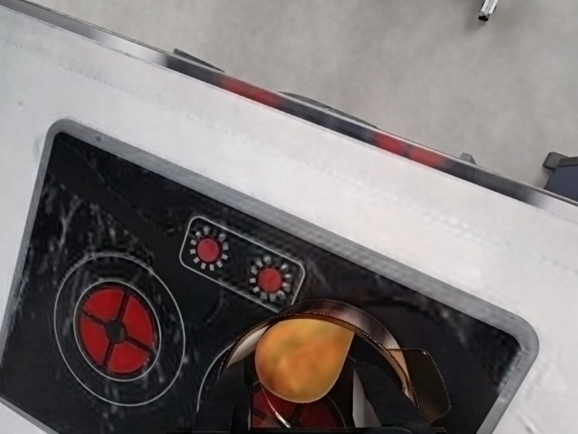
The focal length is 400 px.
Query: Is the spot at column 466, row 209 nearer to the camera than the spot at column 47, row 97, or the other way round?
Result: Pretty sure it's the spot at column 466, row 209.
Query: For this photo, is the spot at column 319, row 392 or the spot at column 93, row 211 closer to the camera?
Result: It's the spot at column 319, row 392.
Query: What's the camera depth reading for the spot at column 50, row 205, in millimetres?
Result: 235 mm, roughly.
